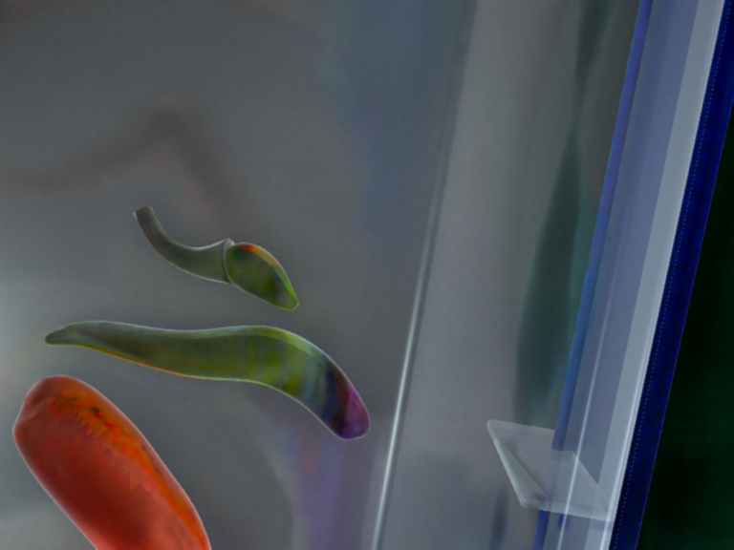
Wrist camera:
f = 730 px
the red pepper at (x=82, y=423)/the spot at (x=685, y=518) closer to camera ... The spot at (x=685, y=518).
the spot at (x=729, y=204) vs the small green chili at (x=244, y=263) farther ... The small green chili at (x=244, y=263).
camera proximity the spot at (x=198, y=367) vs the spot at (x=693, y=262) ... The spot at (x=693, y=262).
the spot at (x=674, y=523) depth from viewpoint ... 6.3 in.
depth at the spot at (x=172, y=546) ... 8.1 in.
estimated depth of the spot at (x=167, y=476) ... 8.5 in.
